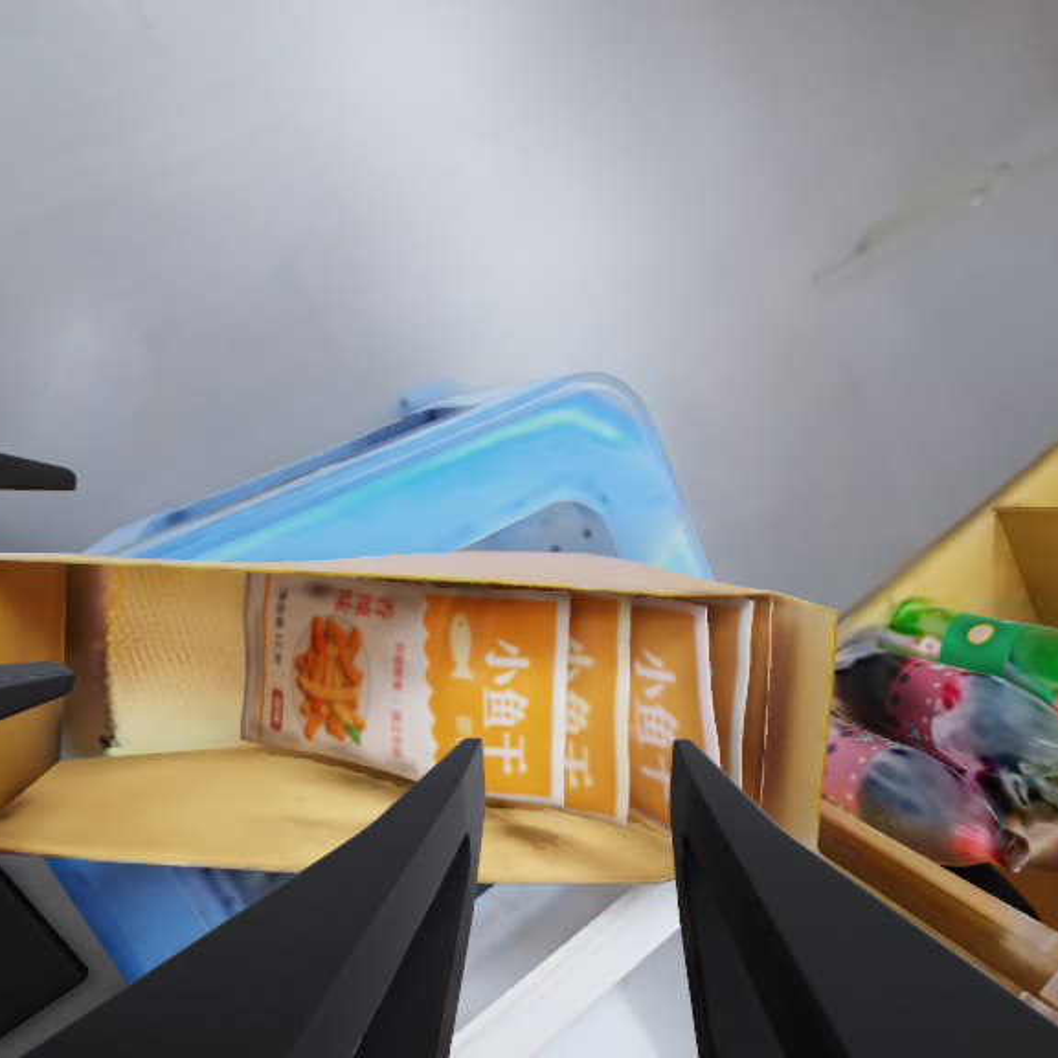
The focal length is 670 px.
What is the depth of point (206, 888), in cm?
23.2
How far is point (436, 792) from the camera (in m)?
0.086
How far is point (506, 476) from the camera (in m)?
0.269
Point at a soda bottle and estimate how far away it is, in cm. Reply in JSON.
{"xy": [945, 697], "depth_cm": 70.4}
